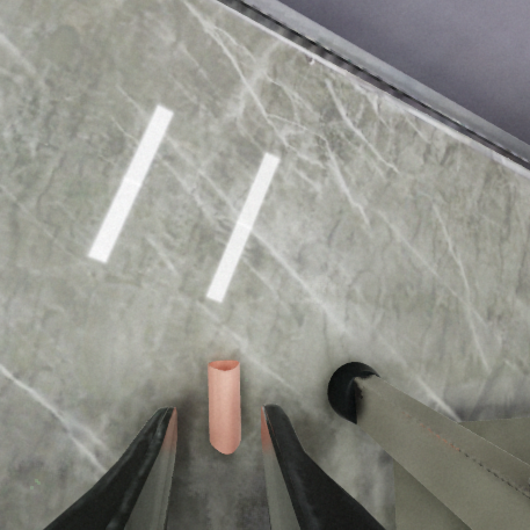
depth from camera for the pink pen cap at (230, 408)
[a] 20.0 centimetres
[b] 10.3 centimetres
[b] 10.3 centimetres
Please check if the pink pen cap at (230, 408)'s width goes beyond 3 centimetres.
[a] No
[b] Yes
[a] No
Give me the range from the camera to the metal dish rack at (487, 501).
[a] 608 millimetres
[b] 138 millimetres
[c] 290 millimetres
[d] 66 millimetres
[d] 66 millimetres
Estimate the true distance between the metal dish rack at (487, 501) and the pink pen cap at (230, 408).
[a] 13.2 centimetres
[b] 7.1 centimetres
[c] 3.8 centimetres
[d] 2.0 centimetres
[b] 7.1 centimetres
